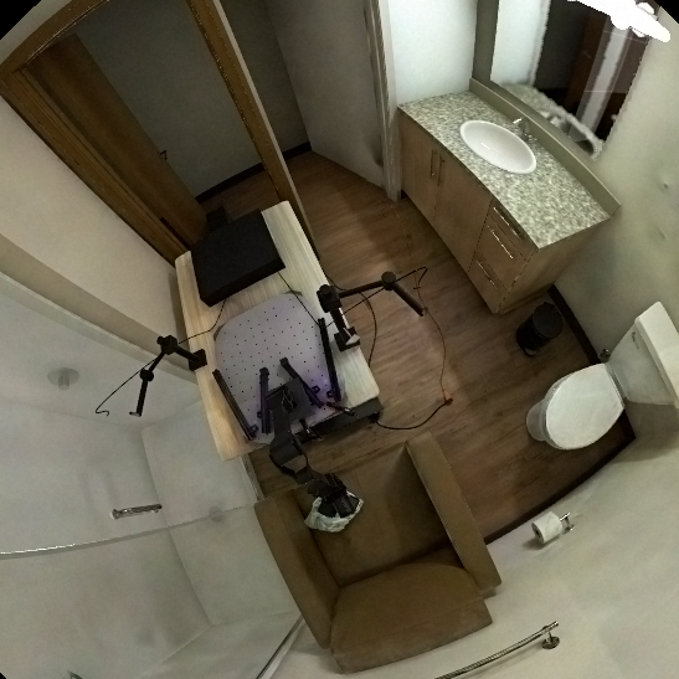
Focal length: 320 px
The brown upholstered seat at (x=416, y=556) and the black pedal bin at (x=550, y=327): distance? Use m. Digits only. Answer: 1.39
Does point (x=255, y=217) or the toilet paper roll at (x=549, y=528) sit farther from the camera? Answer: point (x=255, y=217)
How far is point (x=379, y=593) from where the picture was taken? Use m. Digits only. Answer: 0.96
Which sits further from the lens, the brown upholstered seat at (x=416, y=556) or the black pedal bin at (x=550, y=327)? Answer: black pedal bin
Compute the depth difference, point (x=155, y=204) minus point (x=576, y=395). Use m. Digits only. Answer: 0.20
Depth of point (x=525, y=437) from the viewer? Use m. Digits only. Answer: 1.64
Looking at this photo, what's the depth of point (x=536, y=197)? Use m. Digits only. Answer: 1.19
